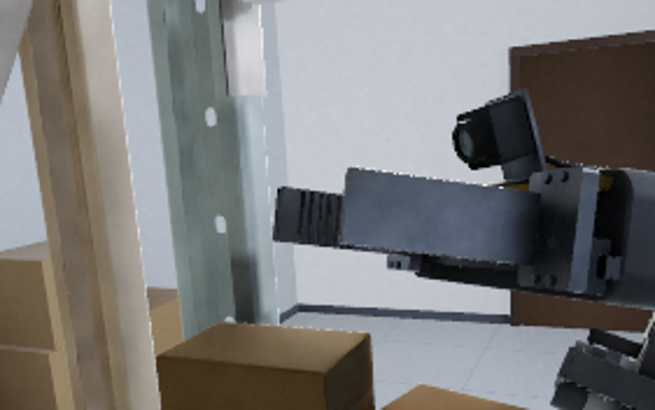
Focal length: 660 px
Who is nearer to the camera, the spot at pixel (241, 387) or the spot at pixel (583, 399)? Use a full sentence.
The nearer to the camera, of the spot at pixel (241, 387) and the spot at pixel (583, 399), is the spot at pixel (241, 387).
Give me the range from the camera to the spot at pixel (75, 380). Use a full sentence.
Relative to the camera, the spot at pixel (75, 380) sits at a depth of 397 millimetres.
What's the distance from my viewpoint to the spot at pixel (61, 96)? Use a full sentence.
The depth at the spot at pixel (61, 96) is 404 millimetres.
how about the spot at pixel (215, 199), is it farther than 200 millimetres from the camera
yep
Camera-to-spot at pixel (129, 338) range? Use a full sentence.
The spot at pixel (129, 338) is at a depth of 384 millimetres.
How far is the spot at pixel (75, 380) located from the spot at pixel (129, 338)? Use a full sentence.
The Euclidean distance from the spot at pixel (75, 380) to the spot at pixel (129, 338) measures 51 millimetres.
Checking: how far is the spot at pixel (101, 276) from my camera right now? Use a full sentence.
Relative to the camera, the spot at pixel (101, 276) sits at a depth of 376 millimetres.
